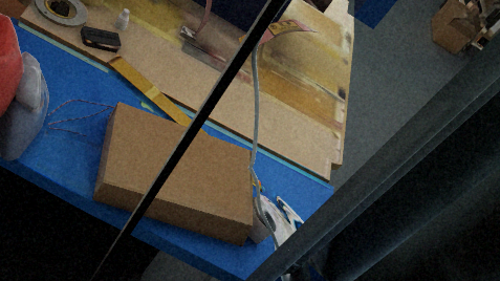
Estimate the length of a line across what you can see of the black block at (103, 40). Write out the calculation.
Real size ~ 10.6 cm
Edge pixels: (80, 35), (121, 44)
Size in pixels = sqrt((121 - 80)**2 + (44 - 35)**2) = 42 px
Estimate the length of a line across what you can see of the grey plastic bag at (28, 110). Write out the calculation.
Real size ~ 8.2 cm
Edge pixels: (9, 103), (44, 116)
Size in pixels = sqrt((44 - 9)**2 + (116 - 103)**2) = 37 px
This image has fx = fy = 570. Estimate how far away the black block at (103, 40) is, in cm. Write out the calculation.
Depth = focal length * real size / size in pixels = 570 * 10.6 / 42 = 143.9 cm
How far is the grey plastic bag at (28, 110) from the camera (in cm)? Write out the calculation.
Depth = focal length * real size / size in pixels = 570 * 8.2 / 37 = 126.3 cm
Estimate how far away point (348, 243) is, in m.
1.407
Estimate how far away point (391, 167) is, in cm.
101.0
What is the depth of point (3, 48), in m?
1.173
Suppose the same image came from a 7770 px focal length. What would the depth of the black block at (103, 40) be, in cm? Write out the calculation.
Depth = focal length * real size / size in pixels = 7770 * 10.6 / 42 = 1961.0 cm
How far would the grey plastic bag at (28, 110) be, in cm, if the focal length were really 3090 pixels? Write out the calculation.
Depth = focal length * real size / size in pixels = 3090 * 8.2 / 37 = 684.8 cm
